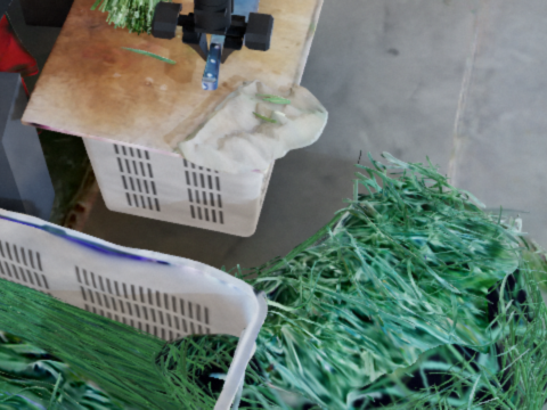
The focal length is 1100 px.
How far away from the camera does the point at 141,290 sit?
5.570 ft

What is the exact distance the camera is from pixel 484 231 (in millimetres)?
1815

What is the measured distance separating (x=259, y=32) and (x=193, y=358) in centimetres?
51.7

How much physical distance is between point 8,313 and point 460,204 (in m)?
0.761

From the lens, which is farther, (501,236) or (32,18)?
(32,18)

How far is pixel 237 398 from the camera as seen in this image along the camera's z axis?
1.601 metres

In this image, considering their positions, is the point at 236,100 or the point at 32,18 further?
the point at 32,18

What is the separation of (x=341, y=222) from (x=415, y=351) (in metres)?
0.269

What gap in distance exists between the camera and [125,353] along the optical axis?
1775mm

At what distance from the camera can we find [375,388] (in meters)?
1.651

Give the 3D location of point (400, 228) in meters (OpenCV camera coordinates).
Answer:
(0.206, 0.038, 1.776)

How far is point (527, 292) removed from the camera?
1773 millimetres

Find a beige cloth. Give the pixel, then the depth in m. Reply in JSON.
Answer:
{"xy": [276, 116], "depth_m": 1.728}

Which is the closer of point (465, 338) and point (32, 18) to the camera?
point (465, 338)

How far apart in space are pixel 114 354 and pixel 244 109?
0.445 metres

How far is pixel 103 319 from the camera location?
5.918ft

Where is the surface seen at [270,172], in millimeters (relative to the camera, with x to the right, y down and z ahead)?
(-5, -62, 2107)

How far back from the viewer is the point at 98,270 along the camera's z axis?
1689mm
